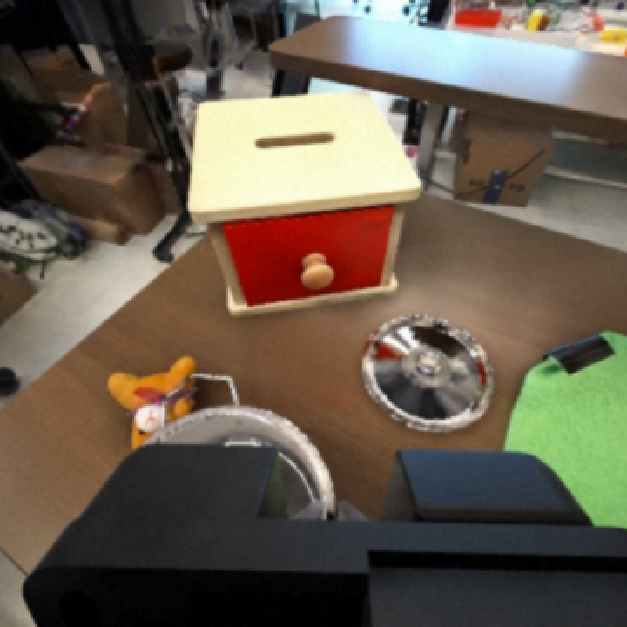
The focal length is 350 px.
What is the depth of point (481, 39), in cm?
35.0
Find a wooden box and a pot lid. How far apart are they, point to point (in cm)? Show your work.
Wooden box: at (281, 242), depth ≈ 24.0 cm
Pot lid: at (446, 363), depth ≈ 26.4 cm
Difference across the image ≈ 14.9 cm
Depth difference = 26.4 - 24.0 = 2.4 cm
Straight-line distance = sqrt(difference across the image^2 + depth difference^2) = sqrt(14.9^2 + 2.4^2) = 15.1 cm
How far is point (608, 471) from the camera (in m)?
0.22
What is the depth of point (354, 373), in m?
0.26
